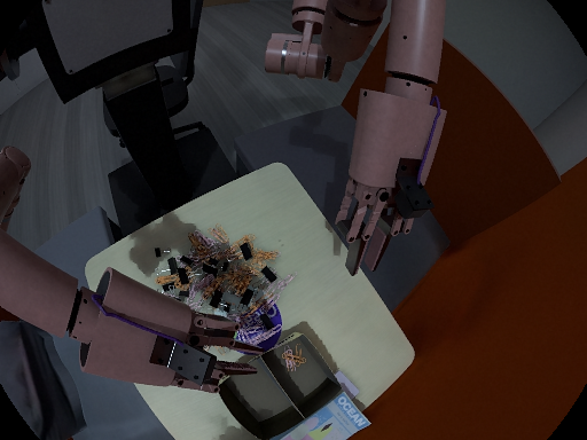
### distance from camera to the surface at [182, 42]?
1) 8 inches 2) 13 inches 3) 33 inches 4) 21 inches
2)

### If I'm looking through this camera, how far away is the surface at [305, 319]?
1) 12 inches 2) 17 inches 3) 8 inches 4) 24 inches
2)

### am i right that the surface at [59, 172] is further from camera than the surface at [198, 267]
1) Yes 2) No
1)

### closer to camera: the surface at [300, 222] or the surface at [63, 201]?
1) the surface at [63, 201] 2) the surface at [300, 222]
2)

